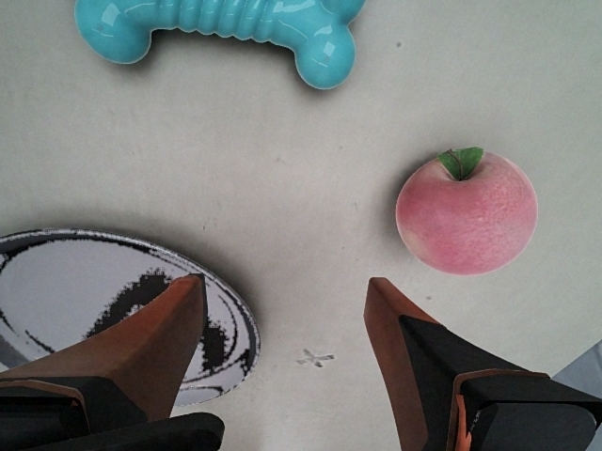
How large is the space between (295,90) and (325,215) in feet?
0.299

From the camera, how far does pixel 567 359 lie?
0.349 meters

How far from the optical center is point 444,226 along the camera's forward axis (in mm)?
151

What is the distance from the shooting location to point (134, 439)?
4.0 cm

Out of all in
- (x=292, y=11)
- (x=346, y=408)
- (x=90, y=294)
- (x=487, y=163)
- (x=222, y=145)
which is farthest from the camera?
(x=346, y=408)

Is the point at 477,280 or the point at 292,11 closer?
the point at 292,11

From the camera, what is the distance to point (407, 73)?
0.168 m

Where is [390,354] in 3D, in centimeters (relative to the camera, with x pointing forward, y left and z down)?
(9.8, -3.1, 4.4)

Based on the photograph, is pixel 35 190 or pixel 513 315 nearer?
pixel 35 190

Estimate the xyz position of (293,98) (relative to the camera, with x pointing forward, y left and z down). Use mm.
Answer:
(173, 5, -77)

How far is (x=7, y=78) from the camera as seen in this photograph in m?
0.162

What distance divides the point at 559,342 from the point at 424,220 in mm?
314

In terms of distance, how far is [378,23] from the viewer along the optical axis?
0.506ft

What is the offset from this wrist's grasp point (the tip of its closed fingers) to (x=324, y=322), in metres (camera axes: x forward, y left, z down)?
(0.170, -0.029, 0.070)

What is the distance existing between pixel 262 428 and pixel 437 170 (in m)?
0.444

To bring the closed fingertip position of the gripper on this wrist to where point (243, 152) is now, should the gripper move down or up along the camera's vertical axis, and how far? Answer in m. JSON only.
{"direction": "up", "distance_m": 0.078}

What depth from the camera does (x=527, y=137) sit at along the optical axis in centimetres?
19.2

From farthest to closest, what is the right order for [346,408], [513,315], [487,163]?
[346,408] > [513,315] > [487,163]

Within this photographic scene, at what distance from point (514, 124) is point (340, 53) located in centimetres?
13.1

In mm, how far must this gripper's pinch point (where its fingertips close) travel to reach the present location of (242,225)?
112

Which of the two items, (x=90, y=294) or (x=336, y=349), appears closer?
(x=90, y=294)

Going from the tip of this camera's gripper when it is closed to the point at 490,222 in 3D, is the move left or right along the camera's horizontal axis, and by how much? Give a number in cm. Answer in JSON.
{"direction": "right", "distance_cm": 9.9}

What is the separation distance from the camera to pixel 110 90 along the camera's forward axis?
0.167 m

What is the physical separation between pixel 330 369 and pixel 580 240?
0.906 feet

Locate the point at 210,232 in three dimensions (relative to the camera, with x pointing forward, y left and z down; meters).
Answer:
(0.226, 0.071, 0.006)

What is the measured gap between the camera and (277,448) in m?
0.469

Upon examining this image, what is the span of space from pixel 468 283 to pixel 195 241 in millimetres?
248
